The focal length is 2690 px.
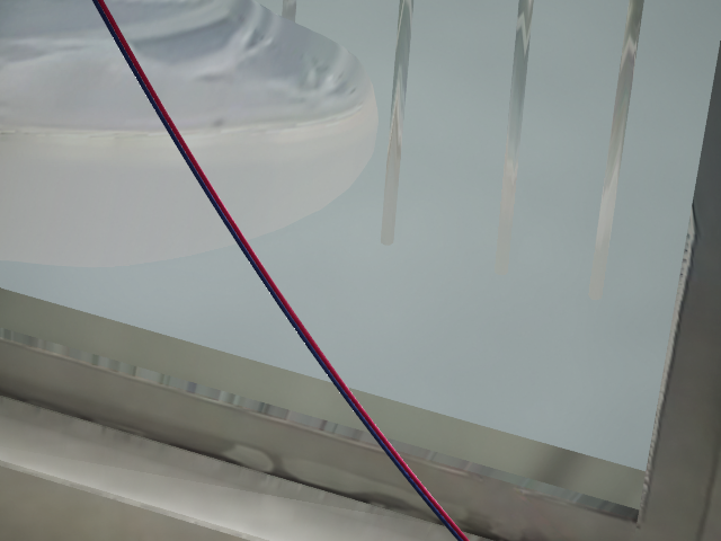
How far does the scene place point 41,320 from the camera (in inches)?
90.16

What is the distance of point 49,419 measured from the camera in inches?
86.31

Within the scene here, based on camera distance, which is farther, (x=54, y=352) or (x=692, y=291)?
(x=54, y=352)

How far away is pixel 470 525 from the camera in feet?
6.953

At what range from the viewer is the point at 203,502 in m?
2.134

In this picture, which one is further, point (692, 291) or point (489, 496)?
point (489, 496)

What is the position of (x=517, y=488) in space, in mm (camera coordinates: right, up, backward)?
(121, -168, -2075)

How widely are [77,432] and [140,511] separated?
0.096 meters

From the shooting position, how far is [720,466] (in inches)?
78.13

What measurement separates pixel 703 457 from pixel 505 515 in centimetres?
18.9

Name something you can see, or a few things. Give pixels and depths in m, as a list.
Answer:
- twin wire (172, 133): 1.885 m

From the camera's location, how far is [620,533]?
2068 millimetres

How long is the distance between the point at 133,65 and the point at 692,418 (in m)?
0.482

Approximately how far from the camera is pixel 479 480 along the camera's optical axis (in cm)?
208.3

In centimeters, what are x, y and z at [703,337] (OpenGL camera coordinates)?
(24.4, -4.8, -191.1)

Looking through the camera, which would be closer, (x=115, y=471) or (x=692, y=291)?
(x=692, y=291)

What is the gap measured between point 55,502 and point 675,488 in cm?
50.3

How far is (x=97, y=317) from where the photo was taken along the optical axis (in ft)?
7.545
